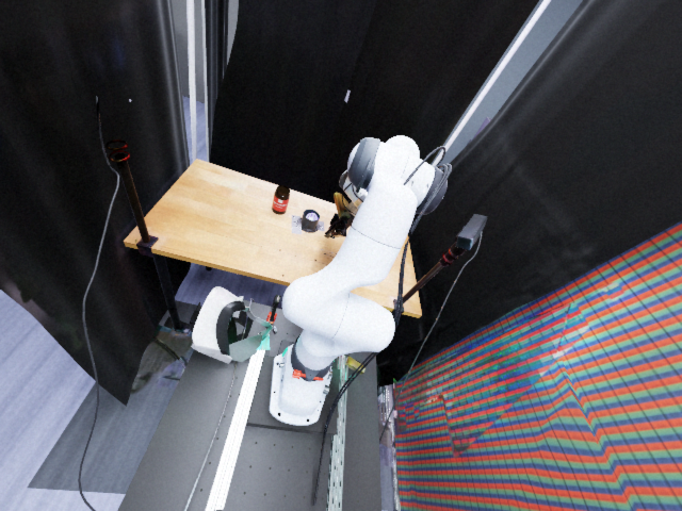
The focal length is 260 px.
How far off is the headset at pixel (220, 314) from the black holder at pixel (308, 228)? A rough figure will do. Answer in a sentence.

They're about 63 centimeters apart.

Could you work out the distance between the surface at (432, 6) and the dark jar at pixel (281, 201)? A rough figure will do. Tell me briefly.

Looks like 100 centimeters.

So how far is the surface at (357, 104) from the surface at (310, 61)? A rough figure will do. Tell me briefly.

Roughly 29 centimeters.

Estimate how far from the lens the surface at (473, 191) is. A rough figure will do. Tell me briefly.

Somewhere near 118 centimeters.

